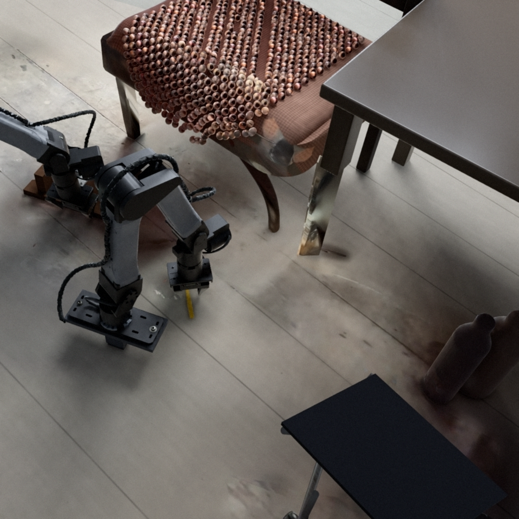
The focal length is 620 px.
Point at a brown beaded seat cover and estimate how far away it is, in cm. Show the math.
Position in the image: (230, 37)
Opposite edges: (128, 70), (364, 37)
Span in pixels = sqrt((364 - 128)^2 + (70 - 37)^2) = 238 px
True span: about 59.0 cm
Distance = focal length * true span / span in pixels = 620 * 59.0 / 238 = 153.7 cm
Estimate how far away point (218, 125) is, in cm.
143.0
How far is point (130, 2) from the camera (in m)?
2.311
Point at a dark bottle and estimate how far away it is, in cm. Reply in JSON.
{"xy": [470, 348], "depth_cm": 124.6}
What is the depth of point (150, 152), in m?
1.127
